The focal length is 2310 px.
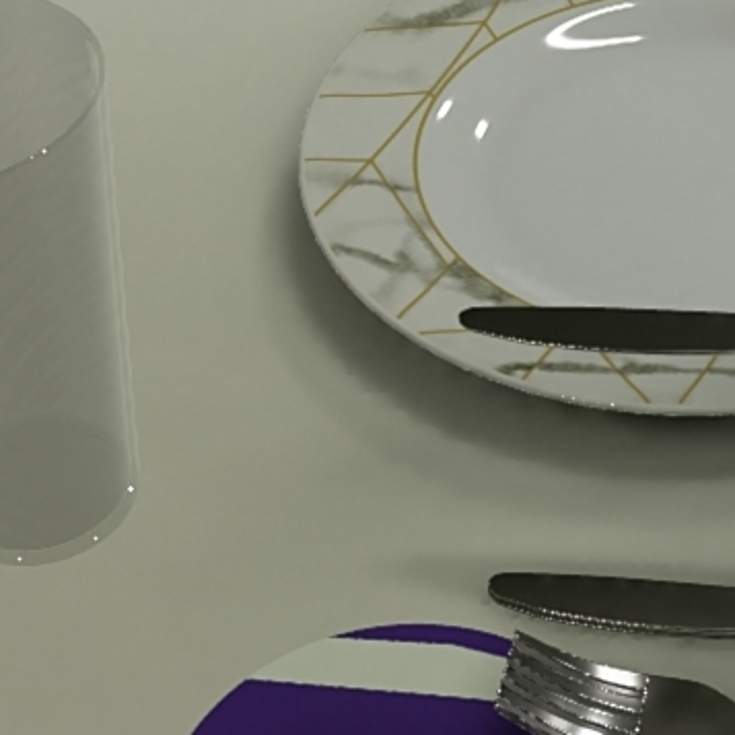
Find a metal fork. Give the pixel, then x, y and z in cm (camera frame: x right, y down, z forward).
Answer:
(659, 709), at (7.5, 8.8, 59.6)

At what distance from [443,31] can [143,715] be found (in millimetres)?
286

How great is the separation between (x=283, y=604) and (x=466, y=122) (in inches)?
8.05

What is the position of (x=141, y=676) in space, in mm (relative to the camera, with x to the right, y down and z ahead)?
(-61, 83, 631)

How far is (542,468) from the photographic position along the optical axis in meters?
0.672

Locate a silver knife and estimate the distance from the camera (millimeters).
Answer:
(639,328), 604 millimeters

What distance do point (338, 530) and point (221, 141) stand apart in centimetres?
18.6

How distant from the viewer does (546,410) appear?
0.689 metres

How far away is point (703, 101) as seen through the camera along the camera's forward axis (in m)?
0.779

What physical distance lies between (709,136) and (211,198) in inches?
6.59

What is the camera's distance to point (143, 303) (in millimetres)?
738

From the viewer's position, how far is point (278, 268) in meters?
0.745

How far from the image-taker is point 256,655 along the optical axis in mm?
633

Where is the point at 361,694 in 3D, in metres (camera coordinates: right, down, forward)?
(-0.001, 0.087, 0.620)

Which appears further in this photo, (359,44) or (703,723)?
(359,44)

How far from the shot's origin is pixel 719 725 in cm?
58.7

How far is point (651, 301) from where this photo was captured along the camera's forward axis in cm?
70.9
